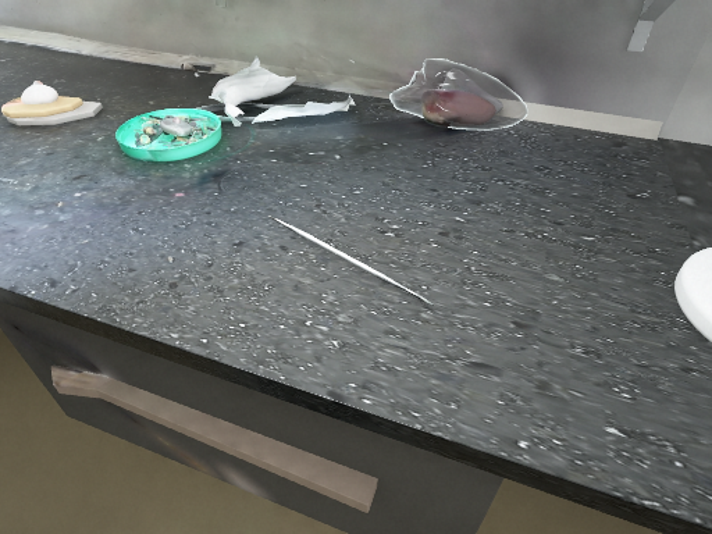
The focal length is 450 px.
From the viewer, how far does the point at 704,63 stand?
0.485m

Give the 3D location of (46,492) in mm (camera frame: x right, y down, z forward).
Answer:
(-735, 537, 1068)

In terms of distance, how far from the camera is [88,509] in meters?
1.041

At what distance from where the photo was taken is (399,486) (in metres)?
0.335

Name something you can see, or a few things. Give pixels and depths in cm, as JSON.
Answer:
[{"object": "dental model", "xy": [32, 106], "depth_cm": 55.3}, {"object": "clear bag", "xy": [452, 95], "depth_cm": 53.8}, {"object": "round green tray", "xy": [206, 142], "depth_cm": 49.3}, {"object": "crumpled white tissue", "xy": [252, 81], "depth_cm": 58.2}]

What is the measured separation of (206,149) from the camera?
0.498m

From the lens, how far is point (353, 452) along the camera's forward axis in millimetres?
328

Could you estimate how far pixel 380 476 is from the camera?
0.337m

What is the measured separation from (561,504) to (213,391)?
1.039m

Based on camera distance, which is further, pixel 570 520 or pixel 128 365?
pixel 570 520

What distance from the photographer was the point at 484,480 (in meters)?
0.288

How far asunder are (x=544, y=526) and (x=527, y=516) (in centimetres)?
3.8

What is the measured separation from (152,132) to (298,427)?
14.58 inches

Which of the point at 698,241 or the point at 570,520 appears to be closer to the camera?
the point at 698,241

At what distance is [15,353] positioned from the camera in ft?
4.509

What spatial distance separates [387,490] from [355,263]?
17.7cm

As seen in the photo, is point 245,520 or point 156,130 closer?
point 156,130

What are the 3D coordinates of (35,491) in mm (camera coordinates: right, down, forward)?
(-763, 534, 1070)
